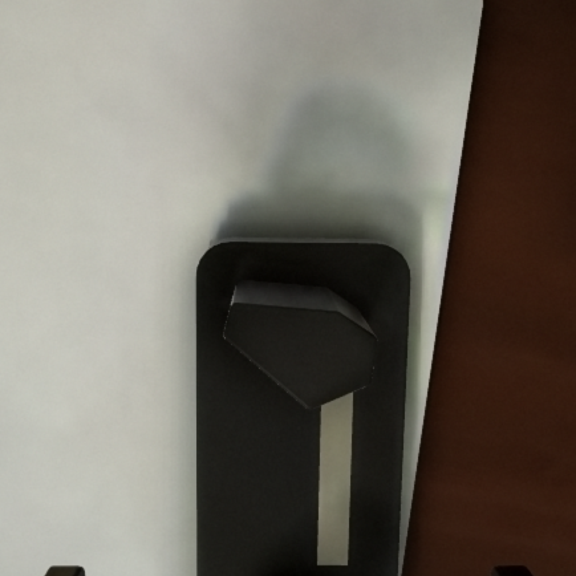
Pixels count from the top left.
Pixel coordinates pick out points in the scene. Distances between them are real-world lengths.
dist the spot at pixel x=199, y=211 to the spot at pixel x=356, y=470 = 8.9 cm
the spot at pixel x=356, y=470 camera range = 20.2 cm
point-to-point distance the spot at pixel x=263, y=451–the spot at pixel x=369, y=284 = 5.8 cm
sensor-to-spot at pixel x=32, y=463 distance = 21.4 cm
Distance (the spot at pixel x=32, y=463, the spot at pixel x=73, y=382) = 3.0 cm
